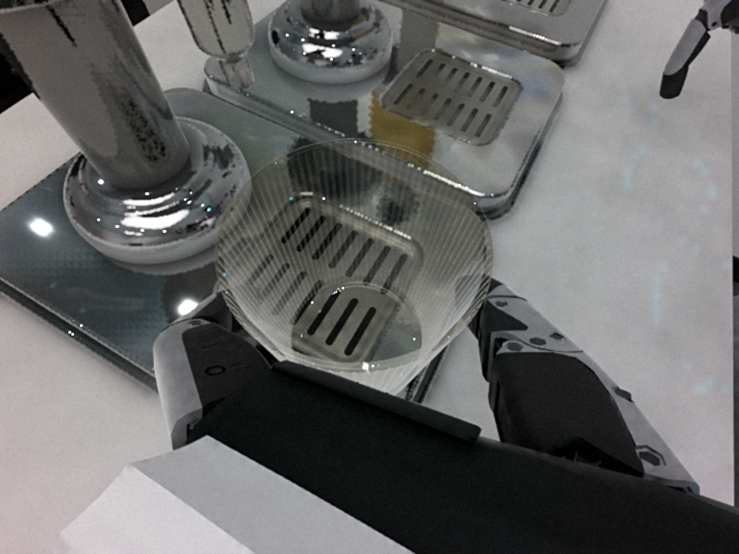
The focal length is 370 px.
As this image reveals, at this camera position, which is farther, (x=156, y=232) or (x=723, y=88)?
(x=723, y=88)

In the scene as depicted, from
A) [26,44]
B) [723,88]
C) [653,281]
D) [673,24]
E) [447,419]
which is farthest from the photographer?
[673,24]

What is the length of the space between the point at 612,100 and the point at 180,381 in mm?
459

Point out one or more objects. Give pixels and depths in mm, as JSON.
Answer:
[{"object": "translucent cup", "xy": [380, 257], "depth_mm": 194}]

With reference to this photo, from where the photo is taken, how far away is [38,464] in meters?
0.20

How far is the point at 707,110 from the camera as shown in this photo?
1.235 feet

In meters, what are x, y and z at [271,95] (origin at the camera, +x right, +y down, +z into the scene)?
(-0.083, -0.155, 0.316)

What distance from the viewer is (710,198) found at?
12.50 inches

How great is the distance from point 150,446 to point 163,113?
7.19 inches

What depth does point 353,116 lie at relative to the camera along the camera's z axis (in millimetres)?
309

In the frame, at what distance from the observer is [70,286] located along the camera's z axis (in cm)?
22.3

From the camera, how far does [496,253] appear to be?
279 millimetres

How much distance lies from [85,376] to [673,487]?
0.896ft

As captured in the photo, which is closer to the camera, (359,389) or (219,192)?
(359,389)

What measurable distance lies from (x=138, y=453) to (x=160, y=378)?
157 millimetres

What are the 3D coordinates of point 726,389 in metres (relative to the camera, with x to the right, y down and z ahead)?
(0.229, 0.072, 0.238)

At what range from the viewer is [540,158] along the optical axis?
330 mm

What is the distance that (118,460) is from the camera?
0.660 ft
